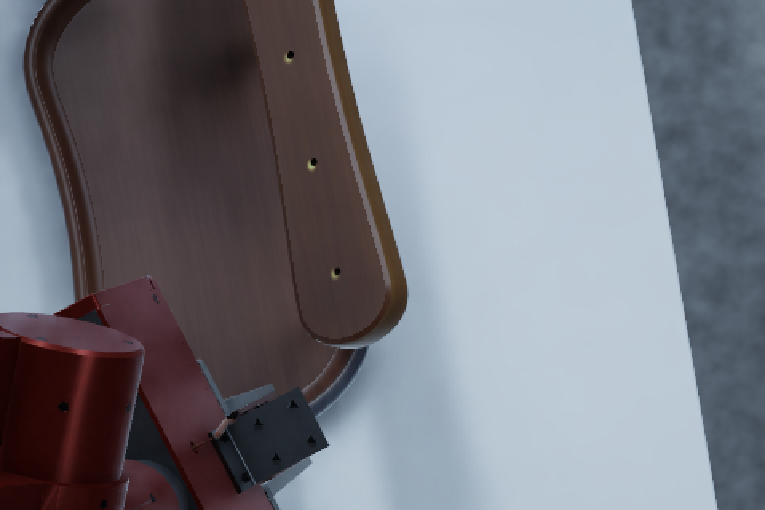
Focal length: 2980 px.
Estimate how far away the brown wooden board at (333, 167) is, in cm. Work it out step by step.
Physical size ~ 4.0 cm
Edges: (277, 178), (371, 161)
Apparent size = sqrt((371 - 277)**2 + (178 - 161)**2) = 96 px
Depth = focal length * physical size / apparent size = 2980 * 4.0 / 96 = 124.2 cm
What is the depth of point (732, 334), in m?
2.20
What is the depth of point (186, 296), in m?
1.37
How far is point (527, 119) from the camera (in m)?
1.42
